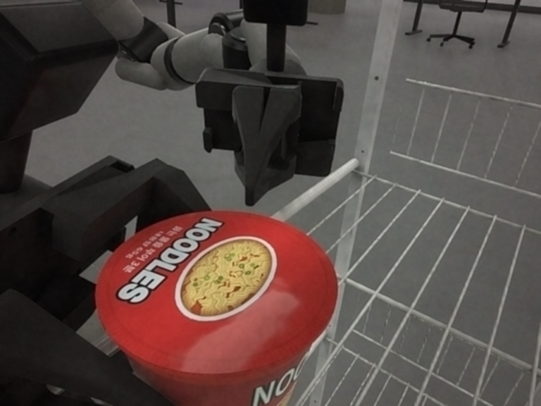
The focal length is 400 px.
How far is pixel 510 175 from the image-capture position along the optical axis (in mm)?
1860

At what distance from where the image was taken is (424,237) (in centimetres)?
137.2

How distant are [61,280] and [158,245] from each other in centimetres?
6.0

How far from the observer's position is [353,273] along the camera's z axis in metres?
1.190

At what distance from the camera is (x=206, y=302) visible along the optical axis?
0.472 feet

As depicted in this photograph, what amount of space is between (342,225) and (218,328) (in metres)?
0.363

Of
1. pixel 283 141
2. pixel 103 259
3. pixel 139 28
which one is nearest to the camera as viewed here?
pixel 283 141

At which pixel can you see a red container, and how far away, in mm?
(228, 274), 157 mm

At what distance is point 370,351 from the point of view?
3.105 ft

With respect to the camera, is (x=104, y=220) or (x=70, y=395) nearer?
(x=104, y=220)

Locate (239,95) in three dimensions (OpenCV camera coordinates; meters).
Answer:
(-0.020, -0.069, 0.254)

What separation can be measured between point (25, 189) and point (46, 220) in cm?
2.0

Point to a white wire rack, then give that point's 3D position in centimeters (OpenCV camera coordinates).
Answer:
[376,67], at (10.2, -13.1, 38.4)

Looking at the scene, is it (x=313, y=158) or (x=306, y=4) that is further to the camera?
(x=313, y=158)

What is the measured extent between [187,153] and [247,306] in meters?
1.788

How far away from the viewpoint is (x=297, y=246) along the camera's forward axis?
0.582ft

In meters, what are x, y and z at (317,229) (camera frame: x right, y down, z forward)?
(0.162, 0.092, 1.380)

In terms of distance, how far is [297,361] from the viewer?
0.476 feet

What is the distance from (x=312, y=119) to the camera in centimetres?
29.5
